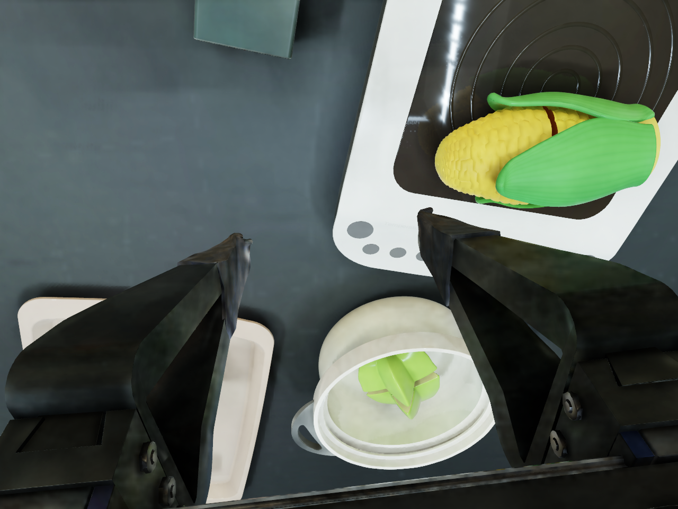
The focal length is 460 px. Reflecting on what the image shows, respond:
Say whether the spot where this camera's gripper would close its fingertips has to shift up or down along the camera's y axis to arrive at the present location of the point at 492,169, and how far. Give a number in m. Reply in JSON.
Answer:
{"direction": "up", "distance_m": 0.025}

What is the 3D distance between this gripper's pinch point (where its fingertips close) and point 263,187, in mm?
104

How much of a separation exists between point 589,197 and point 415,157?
0.234 feet

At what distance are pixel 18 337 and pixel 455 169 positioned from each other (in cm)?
28.4

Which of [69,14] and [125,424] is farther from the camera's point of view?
[69,14]

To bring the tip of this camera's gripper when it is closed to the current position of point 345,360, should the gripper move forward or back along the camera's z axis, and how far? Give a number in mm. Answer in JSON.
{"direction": "forward", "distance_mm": 101}

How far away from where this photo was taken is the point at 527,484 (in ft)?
0.201

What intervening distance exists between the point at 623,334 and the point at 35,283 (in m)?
0.293

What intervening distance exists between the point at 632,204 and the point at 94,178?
27.0 centimetres

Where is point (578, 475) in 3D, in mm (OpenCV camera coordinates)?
(33, 30, 62)

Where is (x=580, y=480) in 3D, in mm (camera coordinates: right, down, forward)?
(32, 30, 61)

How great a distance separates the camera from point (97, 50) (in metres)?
0.199

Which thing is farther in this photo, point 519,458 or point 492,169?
point 492,169

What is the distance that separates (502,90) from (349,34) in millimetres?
71

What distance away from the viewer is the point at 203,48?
0.662 ft

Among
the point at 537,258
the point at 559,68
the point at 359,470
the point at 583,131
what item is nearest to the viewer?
the point at 537,258

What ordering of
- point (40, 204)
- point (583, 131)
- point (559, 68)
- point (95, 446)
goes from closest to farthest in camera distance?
point (95, 446) < point (583, 131) < point (559, 68) < point (40, 204)

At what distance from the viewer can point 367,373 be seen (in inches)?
10.95

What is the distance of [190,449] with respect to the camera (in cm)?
10.3

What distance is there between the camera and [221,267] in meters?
0.121

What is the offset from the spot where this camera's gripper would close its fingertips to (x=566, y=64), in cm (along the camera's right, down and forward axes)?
(9.4, -7.0, 3.4)

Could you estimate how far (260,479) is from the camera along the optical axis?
399 millimetres

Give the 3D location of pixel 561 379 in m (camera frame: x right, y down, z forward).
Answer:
(0.040, 0.022, 0.081)

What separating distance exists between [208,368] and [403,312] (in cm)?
17.1

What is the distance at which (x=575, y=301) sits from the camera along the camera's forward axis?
0.077 meters

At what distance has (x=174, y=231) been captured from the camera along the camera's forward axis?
25.3cm
